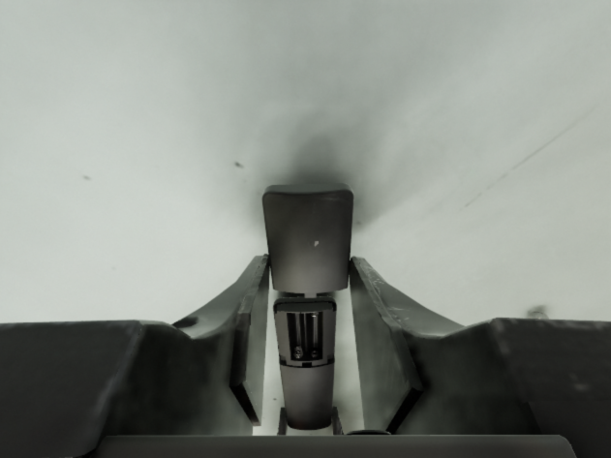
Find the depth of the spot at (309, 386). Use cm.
22.0
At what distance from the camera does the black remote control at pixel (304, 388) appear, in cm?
22.1
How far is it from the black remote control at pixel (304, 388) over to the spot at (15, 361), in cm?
21.9
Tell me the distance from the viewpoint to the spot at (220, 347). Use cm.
6.5
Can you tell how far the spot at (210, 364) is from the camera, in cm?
5.7
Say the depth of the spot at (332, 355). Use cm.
21.0
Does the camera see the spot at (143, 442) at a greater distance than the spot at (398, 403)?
nope
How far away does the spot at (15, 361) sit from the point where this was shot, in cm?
3.0
